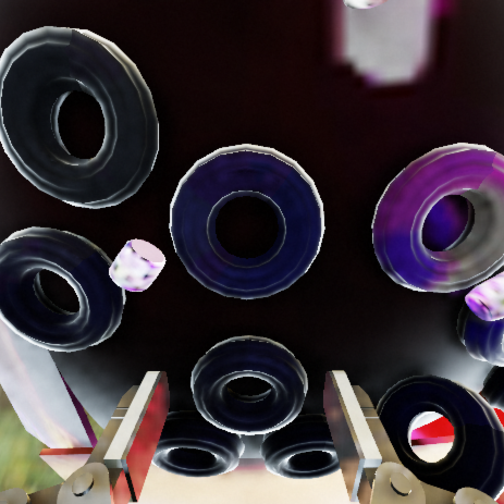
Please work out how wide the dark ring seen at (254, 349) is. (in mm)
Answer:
roughly 49 mm
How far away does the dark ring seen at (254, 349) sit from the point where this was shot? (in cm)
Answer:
roughly 10.7 cm
